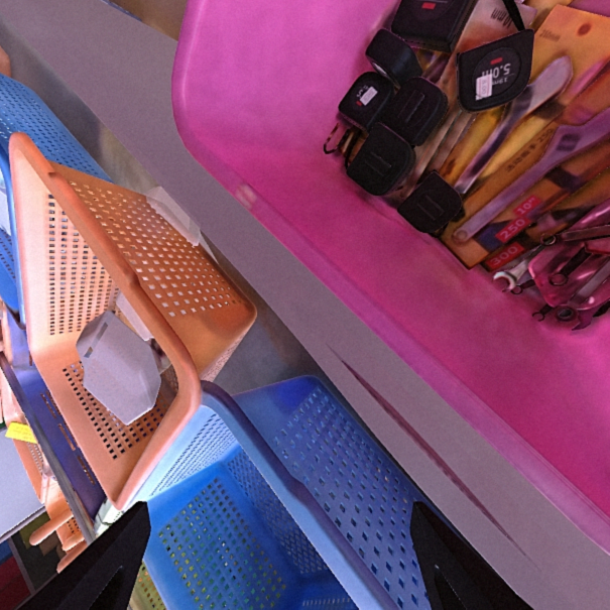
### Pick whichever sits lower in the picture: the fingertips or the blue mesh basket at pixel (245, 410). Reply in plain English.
In the picture, the fingertips appear lower than the blue mesh basket at pixel (245, 410).

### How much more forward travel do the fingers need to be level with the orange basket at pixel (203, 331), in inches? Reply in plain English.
Ignoring sideways offset, the orange basket at pixel (203, 331) is ahead of the fingertips along the gripper's axis by 4.6 inches.

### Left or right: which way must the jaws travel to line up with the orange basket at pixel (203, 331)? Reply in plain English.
In the photo, the orange basket at pixel (203, 331) is found to the left of the gripper.

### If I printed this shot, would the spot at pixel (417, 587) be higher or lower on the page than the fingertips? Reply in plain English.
The spot at pixel (417, 587) is lower in the shot.

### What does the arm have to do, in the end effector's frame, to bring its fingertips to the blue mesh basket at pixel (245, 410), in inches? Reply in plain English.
The fingertips will meet the blue mesh basket at pixel (245, 410) after a gripper-frame move of 1.0 inches to the left, 0.9 inches down and 3.2 inches forward.

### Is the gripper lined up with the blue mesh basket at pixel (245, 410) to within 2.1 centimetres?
Nope.

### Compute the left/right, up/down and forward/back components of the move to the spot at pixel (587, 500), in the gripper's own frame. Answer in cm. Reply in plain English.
The hand-frame displacement from the fingertips to the spot at pixel (587, 500) is 18.3 centimetres to the right, 6.6 centimetres down and 5.6 centimetres forward.

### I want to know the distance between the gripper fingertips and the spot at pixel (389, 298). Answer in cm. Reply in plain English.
The distance separating the spot at pixel (389, 298) from the fingertips is 16.8 centimetres.

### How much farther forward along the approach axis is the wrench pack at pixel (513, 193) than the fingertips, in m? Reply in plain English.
Only counting the approach direction, the wrench pack at pixel (513, 193) is forward of the fingertip plane by 0.301 metres.

